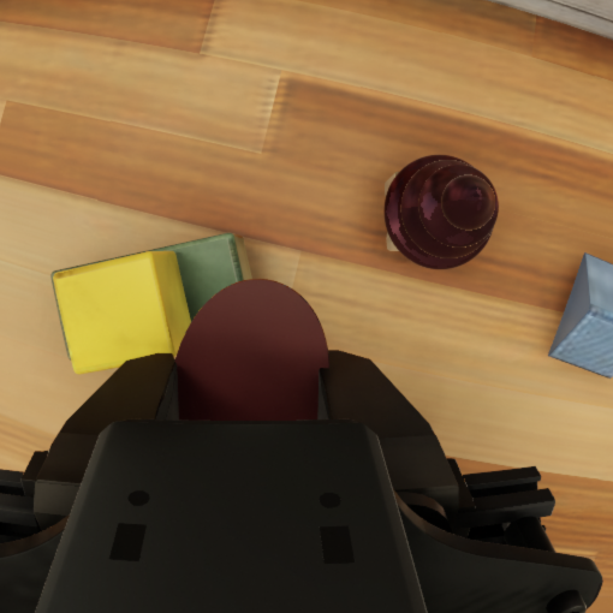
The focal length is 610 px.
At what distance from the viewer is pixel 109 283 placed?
0.154 metres

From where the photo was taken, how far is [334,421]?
0.063 m

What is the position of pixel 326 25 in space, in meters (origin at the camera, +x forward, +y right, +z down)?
(0.204, 0.008, -0.100)

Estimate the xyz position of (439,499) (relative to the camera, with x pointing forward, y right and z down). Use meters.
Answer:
(0.086, 0.019, 0.028)

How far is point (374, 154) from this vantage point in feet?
0.682

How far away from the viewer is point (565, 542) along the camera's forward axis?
0.220 meters

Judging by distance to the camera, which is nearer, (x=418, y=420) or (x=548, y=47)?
(x=418, y=420)

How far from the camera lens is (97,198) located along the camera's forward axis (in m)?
0.210

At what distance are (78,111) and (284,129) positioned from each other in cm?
7.8

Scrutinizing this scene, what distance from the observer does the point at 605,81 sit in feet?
0.670

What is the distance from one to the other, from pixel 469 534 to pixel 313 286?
0.127 metres

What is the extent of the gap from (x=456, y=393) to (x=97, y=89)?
6.75 inches

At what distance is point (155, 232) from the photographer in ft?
0.692

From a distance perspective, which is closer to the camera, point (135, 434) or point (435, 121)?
point (135, 434)

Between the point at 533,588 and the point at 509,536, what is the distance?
0.056ft

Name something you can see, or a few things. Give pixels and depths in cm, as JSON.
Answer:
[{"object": "dark red tiered cone", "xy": [433, 231], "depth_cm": 15.2}, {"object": "blue block", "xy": [608, 308], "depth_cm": 19.4}]

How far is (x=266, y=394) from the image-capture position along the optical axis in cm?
12.5
